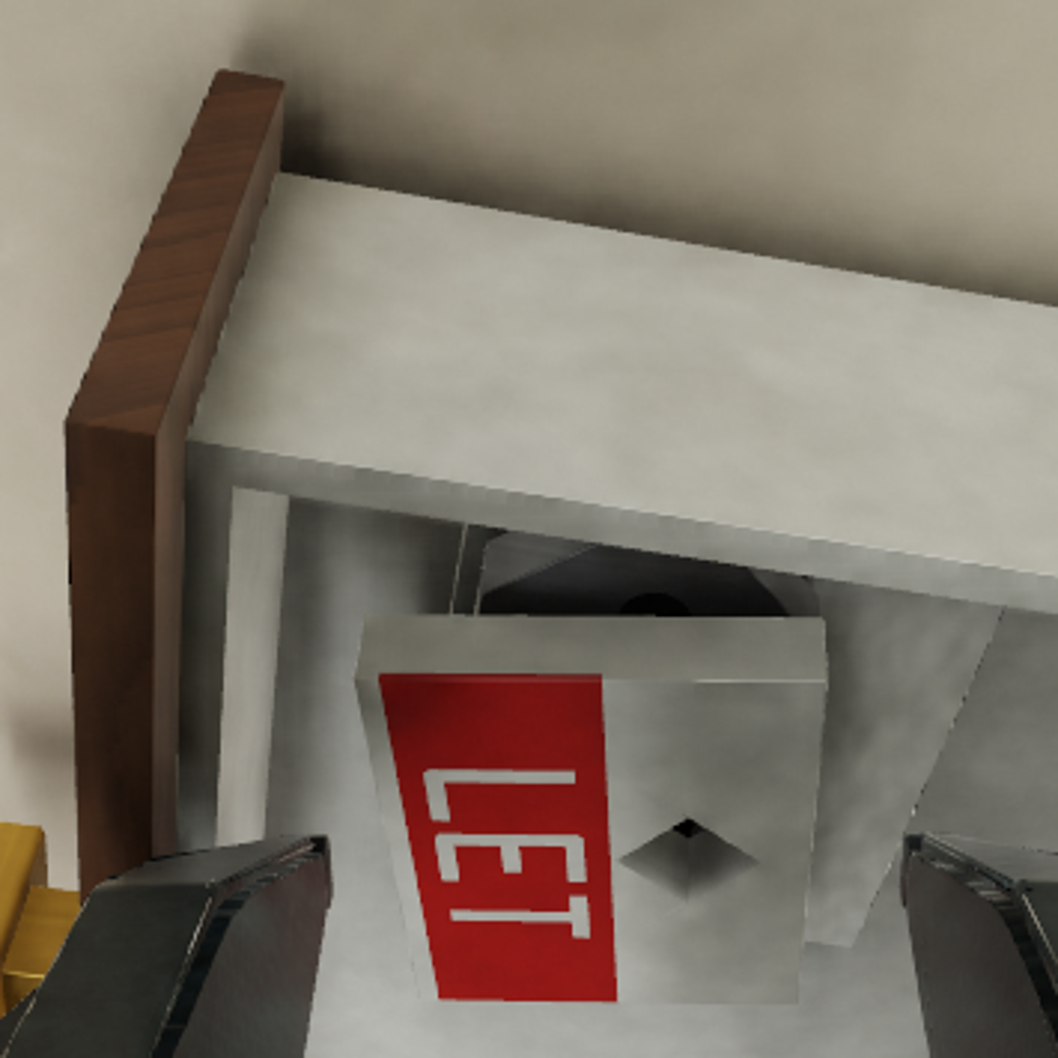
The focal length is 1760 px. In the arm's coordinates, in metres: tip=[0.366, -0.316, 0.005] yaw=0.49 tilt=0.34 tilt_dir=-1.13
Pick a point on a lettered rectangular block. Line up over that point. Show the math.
Lettered rectangular block: at (496, 901)
Where the gripper would land: (618, 769)
Offset right in the picture: about -0.011 m
Offset up in the picture: about -0.018 m
Picture right, in the arm's axes = (cos(yaw), sin(yaw)) = (cos(0.49), sin(0.49)) = (0.882, 0.471)
Picture up, in the arm's axes = (-sin(yaw), cos(yaw)) = (-0.471, 0.882)
Move = offset right * picture right + offset up * picture up = -0.011 * (0.882, 0.471) + (-0.018) * (-0.471, 0.882) = (-0.001, -0.021) m
New position = tip + move = (0.366, -0.316) + (-0.001, -0.021) = (0.365, -0.337) m
Length of the move = sqrt((-0.001)^2 + (-0.021)^2) = 0.021 m
Lined up already (within 0.02 m)? 0.021 >= 0.02, so no
